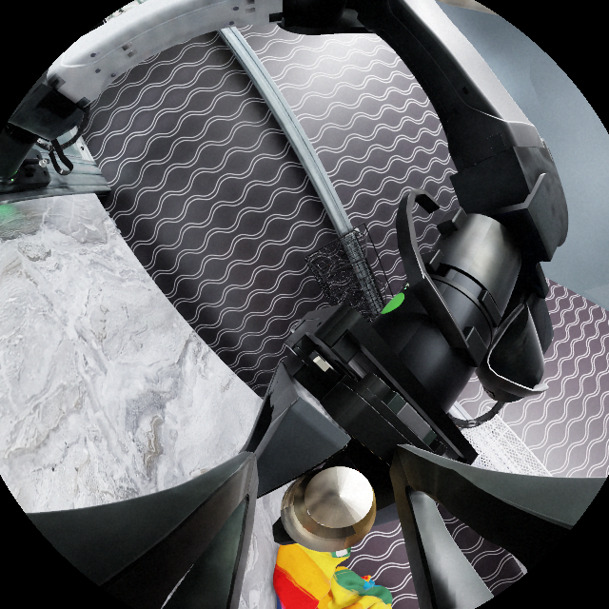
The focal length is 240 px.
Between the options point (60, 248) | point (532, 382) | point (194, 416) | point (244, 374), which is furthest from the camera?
point (244, 374)

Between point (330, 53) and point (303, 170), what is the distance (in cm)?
30.6

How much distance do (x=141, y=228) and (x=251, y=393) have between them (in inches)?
17.91

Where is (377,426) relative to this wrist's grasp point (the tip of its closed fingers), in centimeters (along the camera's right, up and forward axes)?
(1.6, 1.6, 0.2)

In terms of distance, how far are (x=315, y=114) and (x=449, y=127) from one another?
39.2cm

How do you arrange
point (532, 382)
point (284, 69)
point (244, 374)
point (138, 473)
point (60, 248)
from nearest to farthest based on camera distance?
point (532, 382)
point (138, 473)
point (60, 248)
point (284, 69)
point (244, 374)

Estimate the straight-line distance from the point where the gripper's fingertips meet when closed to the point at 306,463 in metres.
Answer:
0.007

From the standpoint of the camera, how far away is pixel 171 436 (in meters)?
0.235

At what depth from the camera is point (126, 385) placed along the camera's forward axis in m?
0.214

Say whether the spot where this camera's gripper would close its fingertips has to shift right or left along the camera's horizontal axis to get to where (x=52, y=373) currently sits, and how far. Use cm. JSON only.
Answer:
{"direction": "left", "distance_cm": 23.4}

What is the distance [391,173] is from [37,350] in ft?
2.188

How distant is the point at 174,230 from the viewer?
0.431m

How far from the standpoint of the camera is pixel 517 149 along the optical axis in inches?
2.94

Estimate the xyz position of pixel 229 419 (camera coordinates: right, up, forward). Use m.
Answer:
(-0.135, -0.208, 0.388)

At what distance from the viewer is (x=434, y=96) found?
0.107m

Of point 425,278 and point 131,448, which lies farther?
point 131,448

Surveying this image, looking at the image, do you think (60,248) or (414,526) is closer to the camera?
(414,526)

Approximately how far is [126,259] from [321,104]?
0.485 metres

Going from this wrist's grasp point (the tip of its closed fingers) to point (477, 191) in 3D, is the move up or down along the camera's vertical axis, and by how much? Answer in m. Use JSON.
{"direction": "up", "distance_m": 0.129}

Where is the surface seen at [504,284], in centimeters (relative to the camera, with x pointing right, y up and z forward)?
(9.8, 1.0, 8.9)

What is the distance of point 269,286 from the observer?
1.760 ft

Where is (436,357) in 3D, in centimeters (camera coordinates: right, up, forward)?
(4.9, -2.0, 7.9)

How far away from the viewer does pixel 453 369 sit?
0.078 m

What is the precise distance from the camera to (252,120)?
1.212 feet

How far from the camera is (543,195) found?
0.248 feet

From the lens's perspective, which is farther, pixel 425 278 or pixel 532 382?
pixel 532 382

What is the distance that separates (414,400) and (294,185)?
47.4 cm
